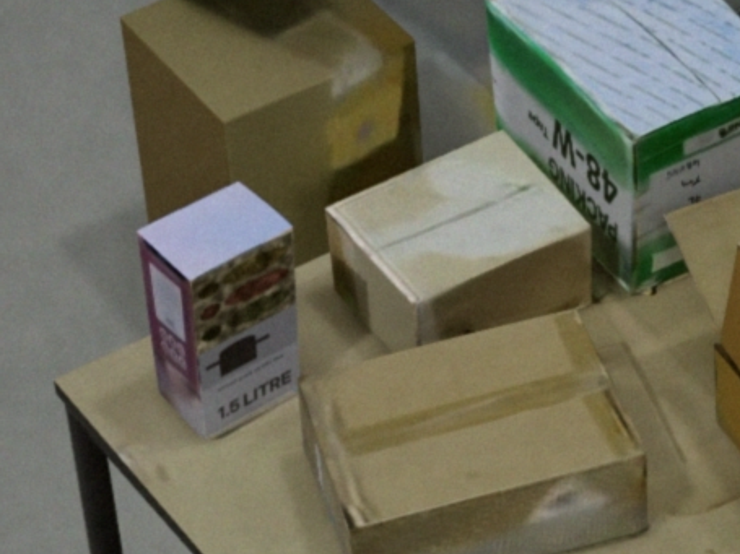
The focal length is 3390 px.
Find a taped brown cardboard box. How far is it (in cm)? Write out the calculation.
Location: (469, 449)
Opposite edges: (320, 492), (629, 415)
Size in the image = sqrt((629 - 320)**2 + (492 - 415)**2) = 318 px
Real size ~ 42.3 cm
Distance = focal length * real size / size in the image = 3390 * 42.3 / 318 = 450.9 cm
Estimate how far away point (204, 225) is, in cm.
458.6
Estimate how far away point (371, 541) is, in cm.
439.7
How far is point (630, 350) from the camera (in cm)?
482.0
